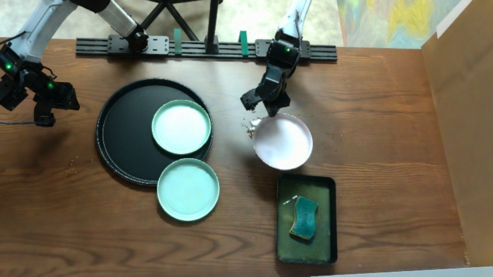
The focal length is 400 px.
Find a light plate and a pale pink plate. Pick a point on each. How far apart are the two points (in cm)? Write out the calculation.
Light plate: pixel (178, 184), depth ≈ 122.0 cm
Pale pink plate: pixel (283, 142), depth ≈ 123.6 cm
Offset across the image ≈ 34.5 cm
Depth offset = 123.6 - 122.0 = 1.6 cm
Total distance = √(offset across the image² + depth offset²) = √(34.5² + 1.6²) = 34.5 cm
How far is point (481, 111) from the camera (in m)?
1.238
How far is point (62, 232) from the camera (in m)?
1.155
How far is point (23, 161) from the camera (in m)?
1.207
